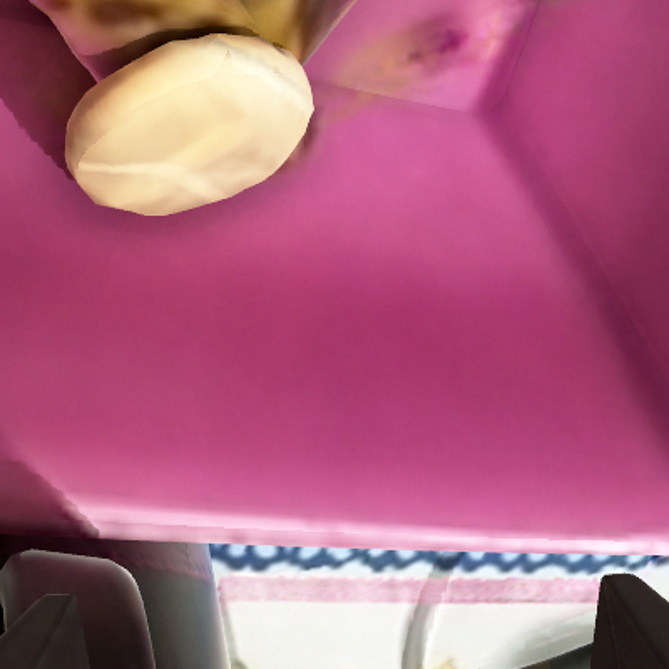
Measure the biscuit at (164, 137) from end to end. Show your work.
Physical span ≈ 4.2 cm
Endpoints: (77, 181), (302, 68)
Span in pixels = √((302 − 77)² + (181 − 68)²) = 252 px
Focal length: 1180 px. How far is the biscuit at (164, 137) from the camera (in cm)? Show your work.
Distance from the camera = focal length × physical span ÷ span in pixels = 1180 × 4.2 ÷ 252 = 19.7 cm
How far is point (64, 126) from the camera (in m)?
0.215
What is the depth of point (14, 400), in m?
0.193
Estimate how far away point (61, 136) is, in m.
0.214
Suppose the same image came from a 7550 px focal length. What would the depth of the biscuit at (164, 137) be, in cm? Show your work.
Distance from the camera = focal length × physical span ÷ span in pixels = 7550 × 4.2 ÷ 252 = 125.8 cm
